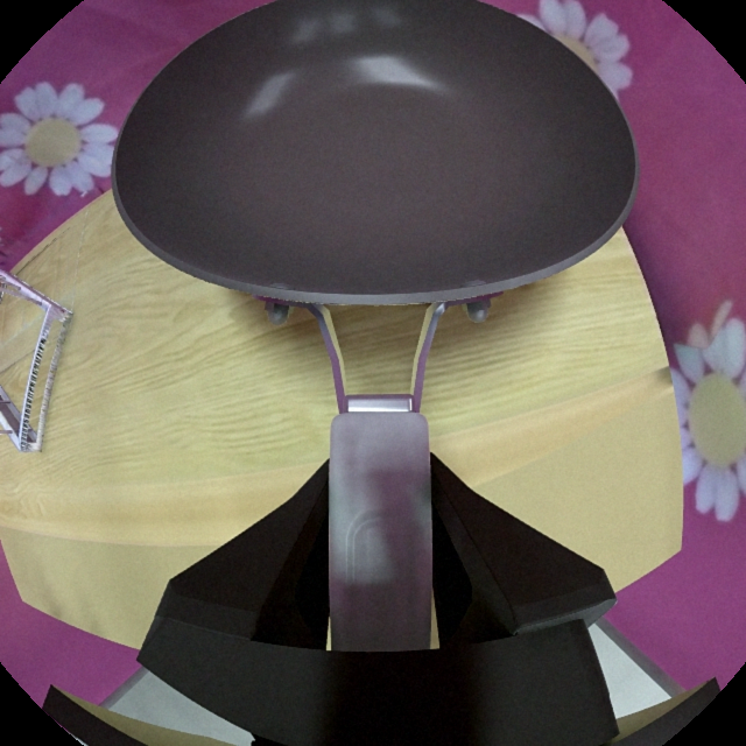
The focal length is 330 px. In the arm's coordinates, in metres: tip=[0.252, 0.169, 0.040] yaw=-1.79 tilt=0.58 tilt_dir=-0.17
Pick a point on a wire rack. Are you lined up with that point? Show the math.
Wire rack: pixel (20, 437)
Where the gripper would land: (384, 440)
Offset right in the picture ≈ -0.435 m
Offset up in the picture ≈ -0.021 m
Picture right, in the arm's axes = (cos(yaw), sin(yaw)) = (cos(-1.79), sin(-1.79)) = (-0.217, -0.976)
Picture up, in the arm's axes = (-sin(yaw), cos(yaw)) = (0.976, -0.217)
Move = offset right × picture right + offset up × picture up = -0.435 × (-0.217, -0.976) + (-0.021) × (0.976, -0.217) = (0.074, 0.429) m
New position = tip + move = (0.252, 0.169) + (0.074, 0.429) = (0.326, 0.598) m
Distance to move = √(0.074² + 0.429²) = 0.435 m
Lined up (within 0.02 m)? 0.435 ≥ 0.02, so no
